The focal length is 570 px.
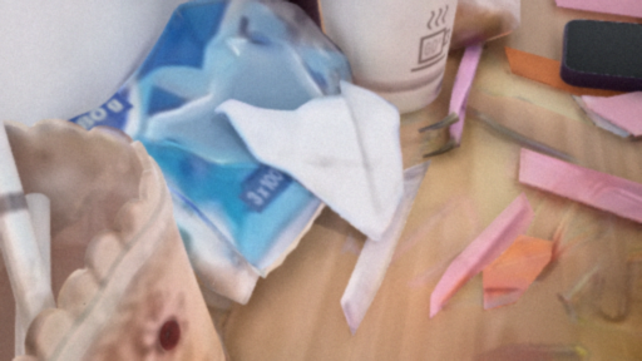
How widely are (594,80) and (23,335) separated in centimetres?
29.7

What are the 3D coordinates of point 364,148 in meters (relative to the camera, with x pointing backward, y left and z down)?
(-0.257, -0.020, -0.015)

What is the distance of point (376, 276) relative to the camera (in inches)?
9.10

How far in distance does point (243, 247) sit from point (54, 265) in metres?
0.069

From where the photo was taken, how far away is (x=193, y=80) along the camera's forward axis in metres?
0.262

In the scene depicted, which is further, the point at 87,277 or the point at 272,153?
the point at 272,153

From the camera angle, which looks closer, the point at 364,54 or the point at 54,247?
the point at 54,247

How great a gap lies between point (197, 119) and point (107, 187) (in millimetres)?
76

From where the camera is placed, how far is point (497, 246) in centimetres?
23.8

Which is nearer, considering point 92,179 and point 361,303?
point 92,179

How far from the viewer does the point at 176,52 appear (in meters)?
0.275

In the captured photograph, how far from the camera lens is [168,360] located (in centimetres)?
15.9

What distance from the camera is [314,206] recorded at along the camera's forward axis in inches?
9.24

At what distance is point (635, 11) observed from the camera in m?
0.378

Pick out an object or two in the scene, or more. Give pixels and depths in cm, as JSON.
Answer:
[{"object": "lilac narrow strip", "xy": [462, 83], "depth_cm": 30.7}, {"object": "white strip", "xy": [381, 255], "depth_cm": 23.9}, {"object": "pink strip", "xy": [510, 218], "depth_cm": 24.9}, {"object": "white tissue", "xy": [316, 156], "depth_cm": 24.6}, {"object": "dark phone", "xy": [594, 52], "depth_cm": 32.9}, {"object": "orange scrap", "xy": [517, 280], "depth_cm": 22.5}]

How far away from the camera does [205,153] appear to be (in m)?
0.234

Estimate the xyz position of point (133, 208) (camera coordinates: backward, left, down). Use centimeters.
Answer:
(-13.5, 4.5, 0.7)

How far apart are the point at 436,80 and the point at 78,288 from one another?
238 mm
